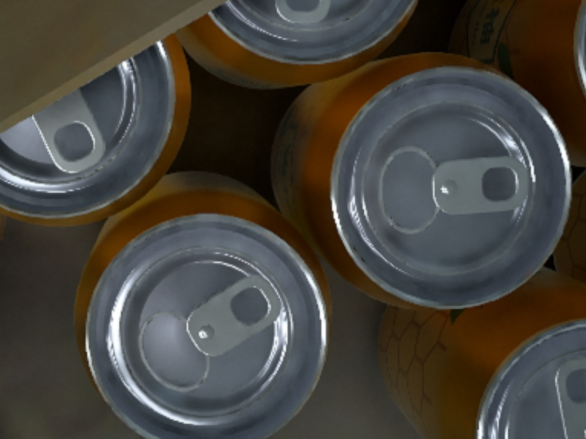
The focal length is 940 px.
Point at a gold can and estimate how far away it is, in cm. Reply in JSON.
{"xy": [468, 228], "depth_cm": 22.6}
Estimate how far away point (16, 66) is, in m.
0.203
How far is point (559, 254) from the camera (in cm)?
30.5
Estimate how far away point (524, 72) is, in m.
0.243
